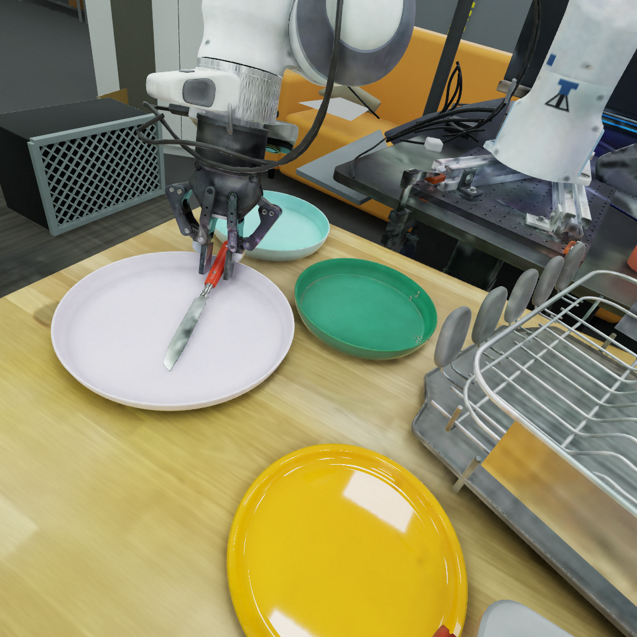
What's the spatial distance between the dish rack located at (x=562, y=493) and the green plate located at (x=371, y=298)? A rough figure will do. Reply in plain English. roughly 34 centimeters
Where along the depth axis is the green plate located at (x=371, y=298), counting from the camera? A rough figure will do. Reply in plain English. I'd estimate 58 centimeters.
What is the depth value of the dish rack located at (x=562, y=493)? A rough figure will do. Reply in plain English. Close to 30 centimeters.
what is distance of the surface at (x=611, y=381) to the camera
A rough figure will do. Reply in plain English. About 51 centimeters.
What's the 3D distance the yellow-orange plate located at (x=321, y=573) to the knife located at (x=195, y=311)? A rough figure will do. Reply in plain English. Straight line: 29 centimeters.
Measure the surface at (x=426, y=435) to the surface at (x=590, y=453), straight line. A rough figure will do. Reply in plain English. Around 13 centimeters.
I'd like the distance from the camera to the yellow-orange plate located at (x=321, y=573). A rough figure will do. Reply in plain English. About 31 centimeters from the camera.
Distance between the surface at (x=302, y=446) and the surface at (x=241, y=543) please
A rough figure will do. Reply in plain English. Around 10 centimeters.
